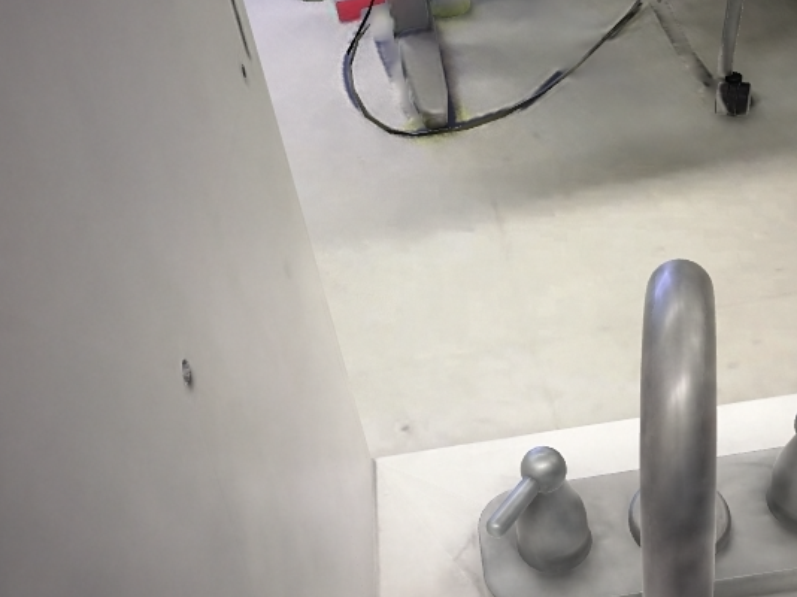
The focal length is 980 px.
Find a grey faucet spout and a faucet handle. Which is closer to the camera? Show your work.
Grey faucet spout: at (672, 463), depth ≈ 24.2 cm
Faucet handle: at (538, 494), depth ≈ 35.6 cm
Depths: 24.2 < 35.6
Closer: grey faucet spout
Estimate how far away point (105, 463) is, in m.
0.146
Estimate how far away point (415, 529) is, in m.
0.416
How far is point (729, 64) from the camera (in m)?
1.435
